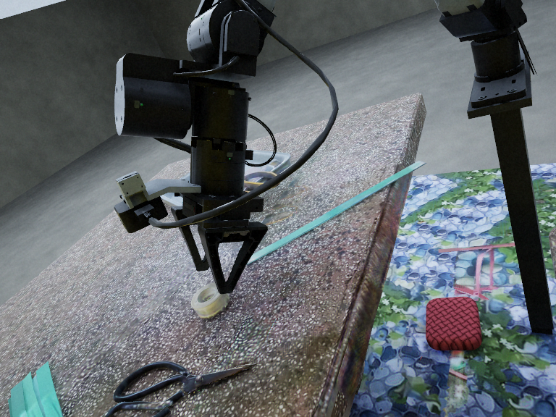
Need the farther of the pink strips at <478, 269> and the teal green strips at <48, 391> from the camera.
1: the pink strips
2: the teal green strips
1
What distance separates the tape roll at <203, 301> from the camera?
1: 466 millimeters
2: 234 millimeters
1
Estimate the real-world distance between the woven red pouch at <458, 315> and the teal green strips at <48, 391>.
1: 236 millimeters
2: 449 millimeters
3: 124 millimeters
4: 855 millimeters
4
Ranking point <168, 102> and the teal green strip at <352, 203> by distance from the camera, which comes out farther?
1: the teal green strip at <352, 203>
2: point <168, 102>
1
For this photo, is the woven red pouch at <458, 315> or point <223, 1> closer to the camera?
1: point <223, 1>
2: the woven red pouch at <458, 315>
1
